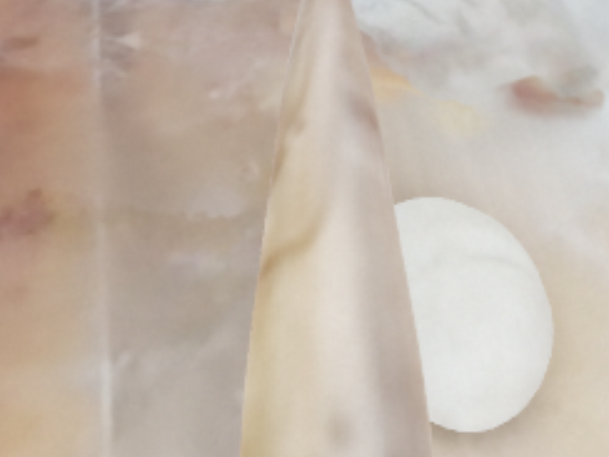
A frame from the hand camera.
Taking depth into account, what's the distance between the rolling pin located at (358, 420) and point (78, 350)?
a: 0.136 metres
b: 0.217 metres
a: 0.136 metres

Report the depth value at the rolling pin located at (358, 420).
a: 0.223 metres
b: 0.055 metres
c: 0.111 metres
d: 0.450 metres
c: 0.111 metres

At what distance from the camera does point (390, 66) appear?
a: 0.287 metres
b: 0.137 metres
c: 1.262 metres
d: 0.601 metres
a: 0.287 metres

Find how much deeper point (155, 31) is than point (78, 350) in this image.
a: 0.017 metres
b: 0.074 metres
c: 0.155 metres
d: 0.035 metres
b: 0.074 metres

